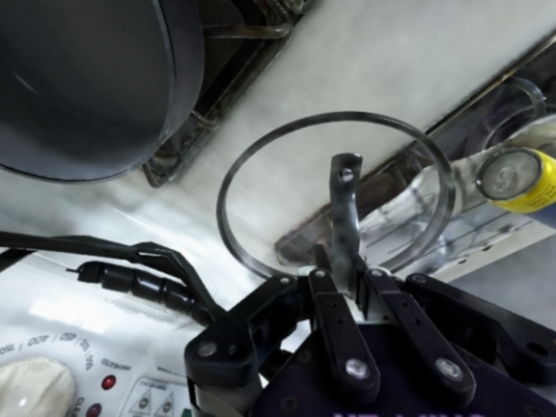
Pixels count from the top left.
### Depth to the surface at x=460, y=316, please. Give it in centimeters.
9.6 cm.

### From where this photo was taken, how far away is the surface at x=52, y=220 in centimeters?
25.4 cm.

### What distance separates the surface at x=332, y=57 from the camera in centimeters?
22.1 cm.

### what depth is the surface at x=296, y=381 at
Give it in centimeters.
7.0 cm.

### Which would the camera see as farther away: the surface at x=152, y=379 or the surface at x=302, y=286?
The surface at x=152, y=379.

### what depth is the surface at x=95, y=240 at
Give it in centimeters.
10.2 cm.

